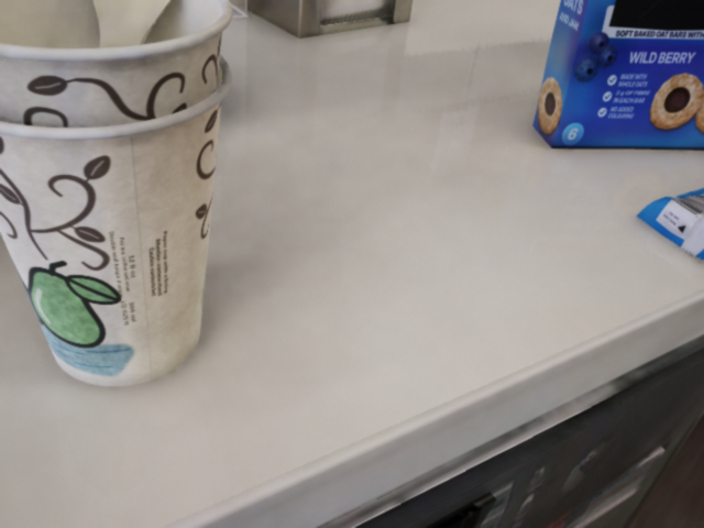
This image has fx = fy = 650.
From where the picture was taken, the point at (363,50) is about 58 centimetres away.
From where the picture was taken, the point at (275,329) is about 28 centimetres away.
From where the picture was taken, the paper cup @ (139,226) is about 20 centimetres away.
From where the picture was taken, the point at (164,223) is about 21 centimetres away.
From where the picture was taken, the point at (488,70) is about 57 centimetres away.
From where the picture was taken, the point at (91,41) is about 24 centimetres away.
